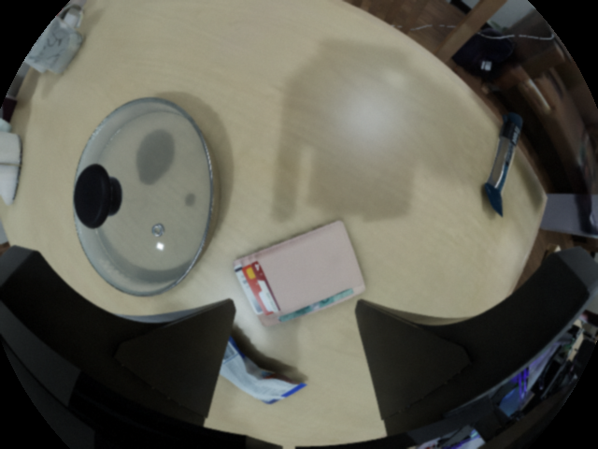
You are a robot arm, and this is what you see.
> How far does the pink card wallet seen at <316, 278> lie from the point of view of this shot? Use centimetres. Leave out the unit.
19.8
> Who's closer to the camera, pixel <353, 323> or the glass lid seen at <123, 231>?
glass lid seen at <123, 231>
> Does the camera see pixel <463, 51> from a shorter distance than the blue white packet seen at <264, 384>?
no
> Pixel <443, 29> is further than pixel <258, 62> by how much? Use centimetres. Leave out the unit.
67.3
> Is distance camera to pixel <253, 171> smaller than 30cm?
yes
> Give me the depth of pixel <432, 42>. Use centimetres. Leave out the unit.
87.9
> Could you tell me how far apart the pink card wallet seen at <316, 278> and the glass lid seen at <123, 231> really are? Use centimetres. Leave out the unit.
18.2
